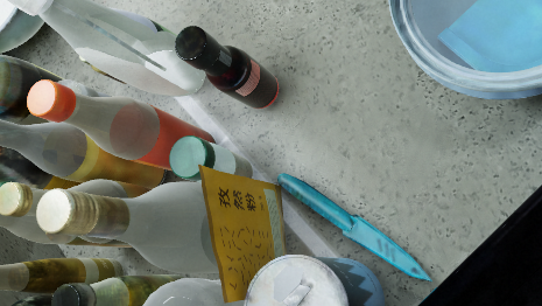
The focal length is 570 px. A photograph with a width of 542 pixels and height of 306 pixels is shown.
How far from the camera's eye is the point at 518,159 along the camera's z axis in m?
0.54

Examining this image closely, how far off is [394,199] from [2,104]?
0.41 meters

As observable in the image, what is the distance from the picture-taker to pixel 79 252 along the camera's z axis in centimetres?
70.9

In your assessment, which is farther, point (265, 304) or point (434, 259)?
point (434, 259)

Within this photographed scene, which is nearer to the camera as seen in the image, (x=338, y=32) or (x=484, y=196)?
(x=484, y=196)

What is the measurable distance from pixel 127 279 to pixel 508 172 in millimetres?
374

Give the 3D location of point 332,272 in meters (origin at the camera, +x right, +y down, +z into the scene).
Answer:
(0.048, 0.092, 0.444)

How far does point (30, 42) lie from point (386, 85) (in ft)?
1.67

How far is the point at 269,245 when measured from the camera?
0.55m

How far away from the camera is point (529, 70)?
45.1cm

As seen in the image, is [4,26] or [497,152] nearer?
[497,152]

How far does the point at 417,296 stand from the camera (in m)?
0.55

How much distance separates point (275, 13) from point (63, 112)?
0.30 m

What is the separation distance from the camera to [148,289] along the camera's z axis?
0.56 metres

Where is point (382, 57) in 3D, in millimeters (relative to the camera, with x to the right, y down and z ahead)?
(119, -101, 606)

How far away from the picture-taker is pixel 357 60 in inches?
24.26

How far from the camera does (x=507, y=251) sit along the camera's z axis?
47.8 centimetres
